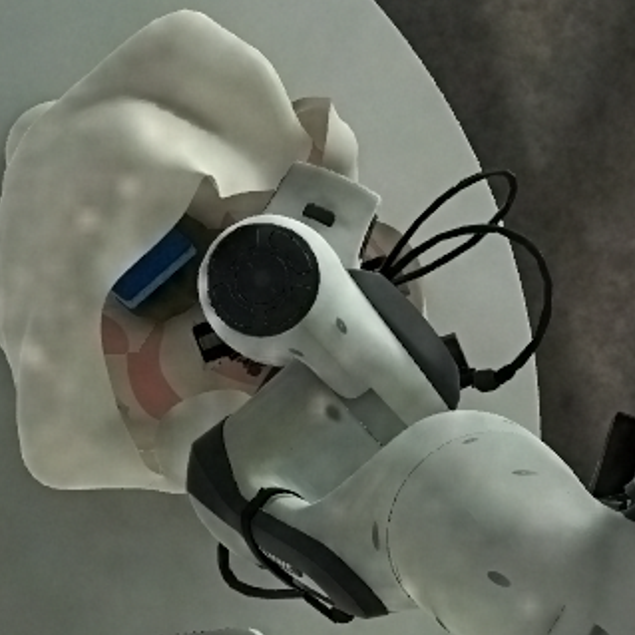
How far away does point (8, 34) sit from the point where this was shot?
Options: 2.2 m | 1.5 m
2.2 m
So how far away from us is point (233, 56) in this picture?
Options: 0.3 m | 1.0 m | 0.5 m | 2.0 m
2.0 m
the depth at point (98, 476)?
Options: 3.4 m | 2.0 m
2.0 m
is point (180, 82) further away than 0.8 m from cam
Options: No | Yes
Yes
